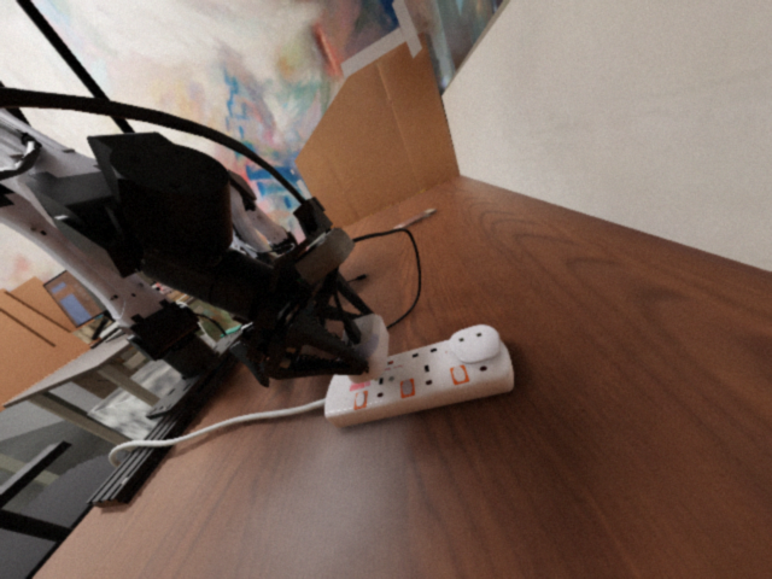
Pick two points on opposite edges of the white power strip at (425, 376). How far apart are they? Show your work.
Actual span ≈ 20.4 cm
Edges: (325, 398), (510, 359)
Apparent span = √((510 - 325)² + (398 - 359)²) = 189 px
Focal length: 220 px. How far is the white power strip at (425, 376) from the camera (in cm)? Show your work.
Distance from the camera = focal length · actual span / apparent span = 220 · 20.4 / 189 = 23.7 cm
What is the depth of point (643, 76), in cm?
24.3
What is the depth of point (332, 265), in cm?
17.0
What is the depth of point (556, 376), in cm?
20.3
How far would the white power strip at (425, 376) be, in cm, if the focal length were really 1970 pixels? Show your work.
Distance from the camera = focal length · actual span / apparent span = 1970 · 20.4 / 189 = 212.6 cm
